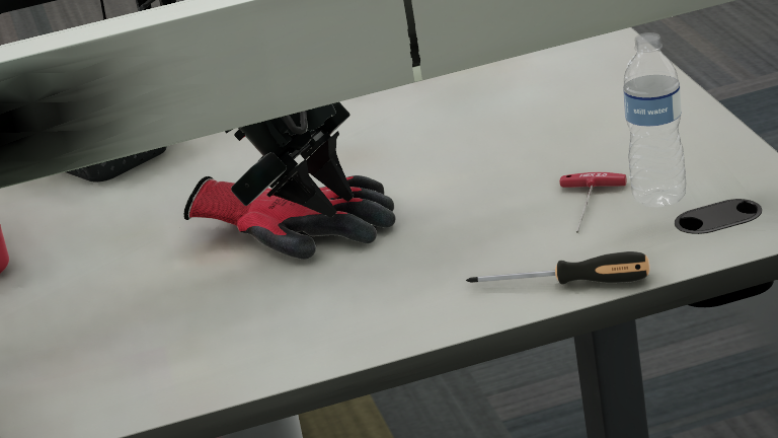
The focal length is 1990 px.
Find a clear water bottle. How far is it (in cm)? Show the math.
Position in the image: (643, 96)
Endpoints: (649, 52), (659, 206)
Size in pixels = √((659 − 649)² + (206 − 52)²) = 154 px
Real size ≈ 18.2 cm
Distance from the camera = focal length × real size / size in pixels = 1990 × 18.2 / 154 = 235.2 cm
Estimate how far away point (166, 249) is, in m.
2.378
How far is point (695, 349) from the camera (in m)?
3.421
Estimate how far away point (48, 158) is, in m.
1.865
